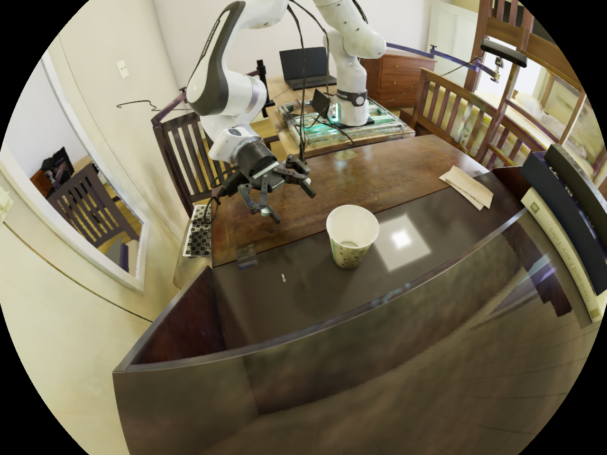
**Question:** From the camera's point of view, is the white patterned coffee cup near (358, 233) or the spot at (163, 323) farther away?
**Answer:** the white patterned coffee cup near (358, 233)

**Question:** From the camera's point of view, is the thick dark blue book near (539, 177) or the spot at (344, 118) farther away?
**Answer:** the spot at (344, 118)

**Question:** From the camera's point of view, is the brown folded paper near (484, 195) or the chair near (170, 158) farther away?
**Answer:** the chair

